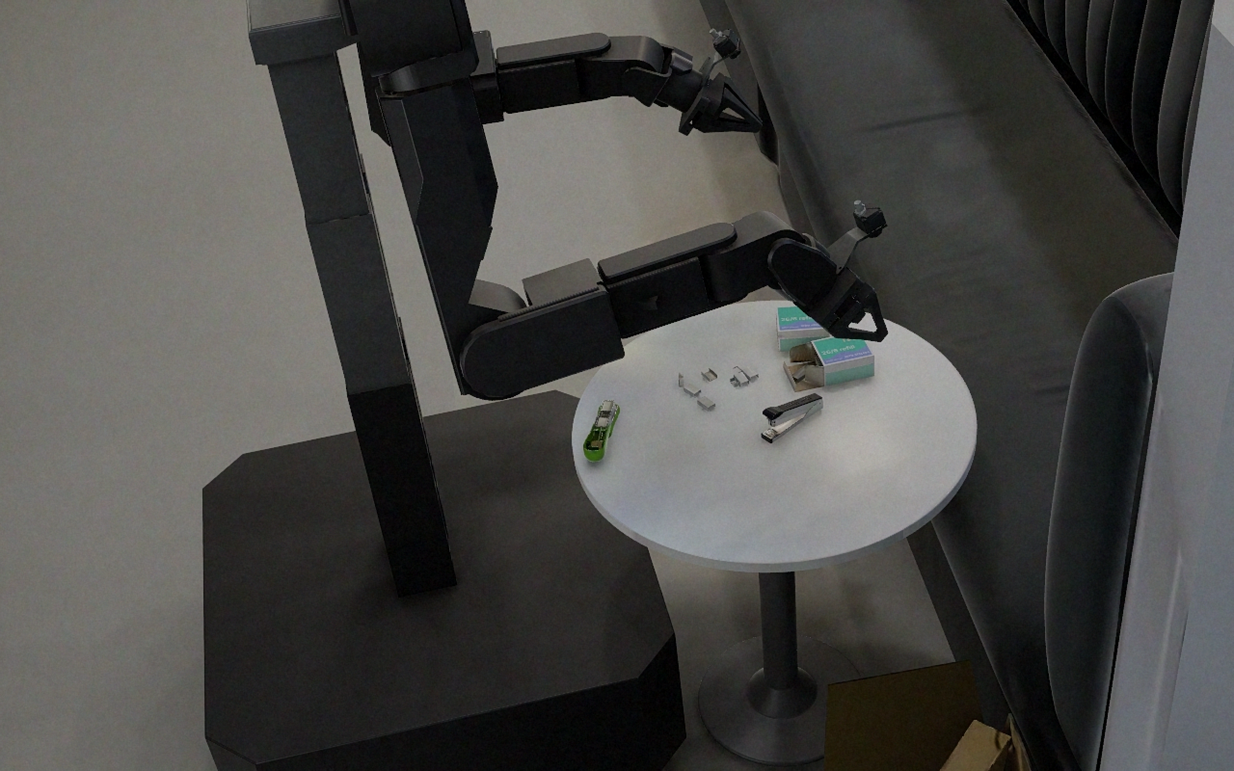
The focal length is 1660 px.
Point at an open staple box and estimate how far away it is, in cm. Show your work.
Pixel: (843, 357)
Edge pixels: (783, 370), (873, 352)
Size in the image = sqrt((873 - 783)^2 + (370 - 352)^2) = 92 px
True size ≈ 11.5 cm
Depth = focal length * true size / size in the image = 1660 * 11.5 / 92 = 207.5 cm
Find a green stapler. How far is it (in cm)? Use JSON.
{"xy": [603, 430], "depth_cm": 202.2}
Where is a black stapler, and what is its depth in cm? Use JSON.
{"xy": [785, 415], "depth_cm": 199.4}
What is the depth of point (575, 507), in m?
2.337
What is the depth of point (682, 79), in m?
2.161
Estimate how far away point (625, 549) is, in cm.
226.1
